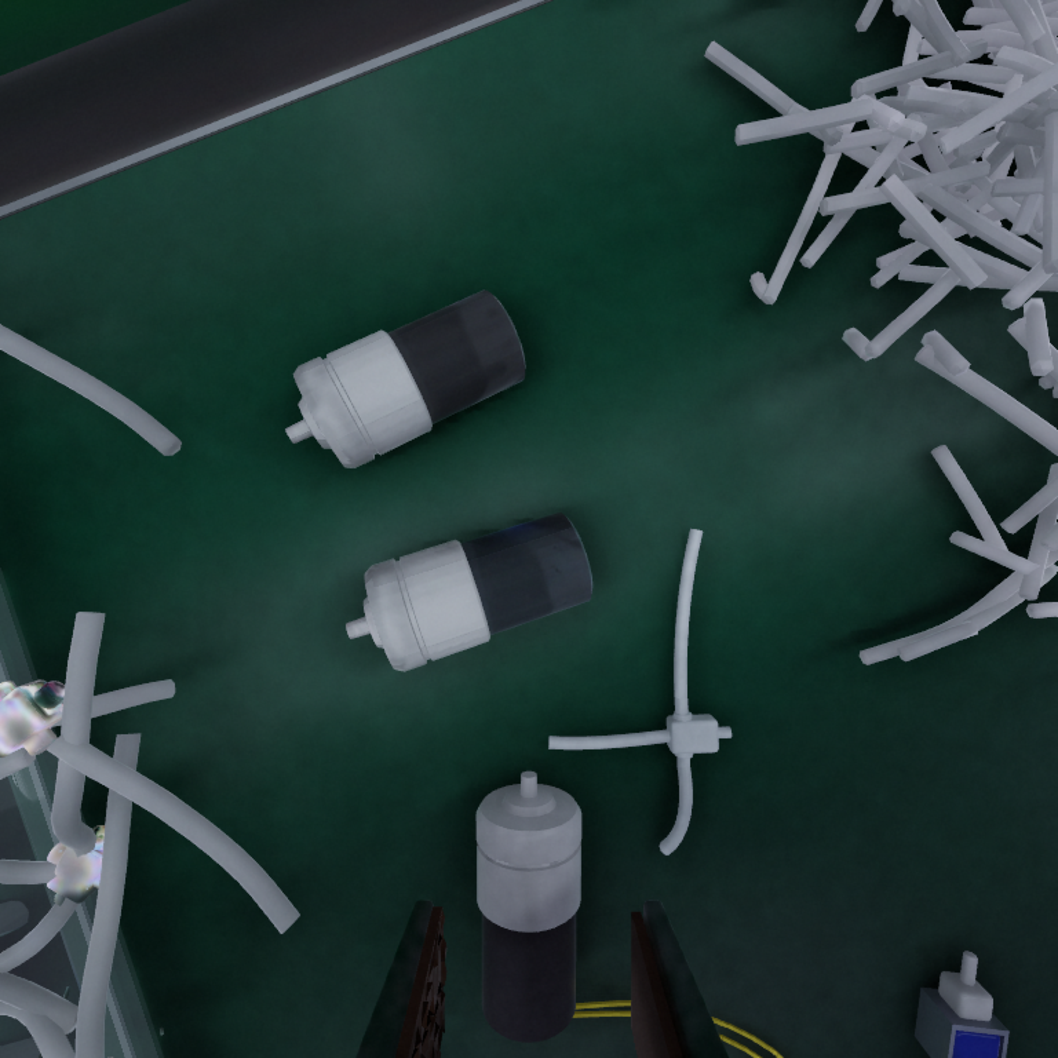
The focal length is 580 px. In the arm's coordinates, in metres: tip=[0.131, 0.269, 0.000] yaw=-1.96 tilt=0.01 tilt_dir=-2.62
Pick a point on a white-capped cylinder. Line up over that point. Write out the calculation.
White-capped cylinder: at (413, 615)
Spot straight below the gripper: (537, 917)
Gap right in the image: about -0.027 m
Gap up in the image: about 0.072 m
Image right, in the arm's axes = (cos(yaw), sin(yaw)) = (cos(-1.96), sin(-1.96)) = (-0.379, -0.925)
Image up, in the arm's axes = (-sin(yaw), cos(yaw)) = (0.925, -0.379)
Move = gap right * image right + gap up * image up = -0.027 * (-0.379, -0.925) + 0.072 * (0.925, -0.379) = (0.077, -0.002) m
Goal = tip + move = (0.131, 0.269) + (0.077, -0.002) = (0.208, 0.267) m
Distance to move = sqrt(0.077^2 + (-0.002)^2) = 0.077 m
Already lined up (within 0.02 m)? 0.077 >= 0.02, so no
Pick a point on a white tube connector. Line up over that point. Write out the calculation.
White tube connector: at (701, 734)
Spot straight below the gripper: (537, 917)
Gap right in the image: about 0.045 m
Gap up in the image: about 0.036 m
Image right, in the arm's axes = (cos(yaw), sin(yaw)) = (cos(-1.96), sin(-1.96)) = (-0.379, -0.925)
Image up, in the arm's axes = (-sin(yaw), cos(yaw)) = (0.925, -0.379)
Move = gap right * image right + gap up * image up = 0.045 * (-0.379, -0.925) + 0.036 * (0.925, -0.379) = (0.016, -0.055) m
Goal = tip + move = (0.131, 0.269) + (0.016, -0.055) = (0.147, 0.214) m
Distance to move = sqrt(0.016^2 + (-0.055)^2) = 0.057 m
Already lined up (within 0.02 m)? 0.057 >= 0.02, so no
